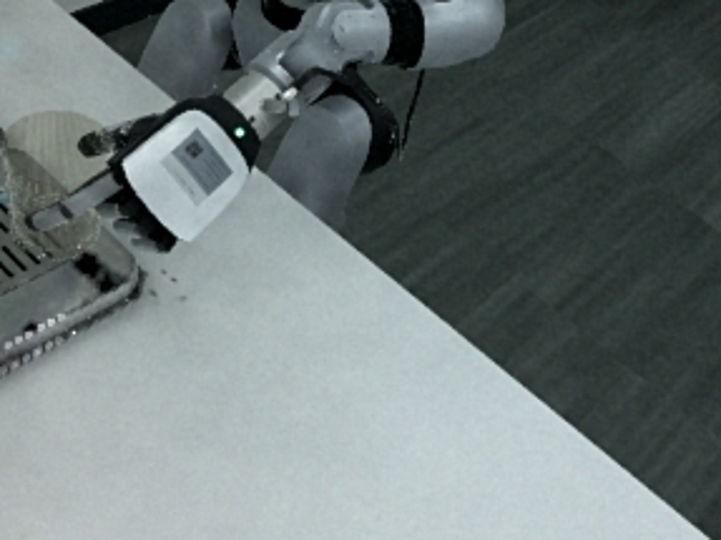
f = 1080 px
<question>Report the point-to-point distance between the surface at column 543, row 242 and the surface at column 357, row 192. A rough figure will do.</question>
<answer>0.4m</answer>
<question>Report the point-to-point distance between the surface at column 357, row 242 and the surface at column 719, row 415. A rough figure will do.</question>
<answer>0.8m</answer>
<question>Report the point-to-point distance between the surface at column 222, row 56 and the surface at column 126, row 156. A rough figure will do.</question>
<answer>0.5m</answer>
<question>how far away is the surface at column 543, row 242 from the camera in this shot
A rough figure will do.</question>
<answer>2.2m</answer>
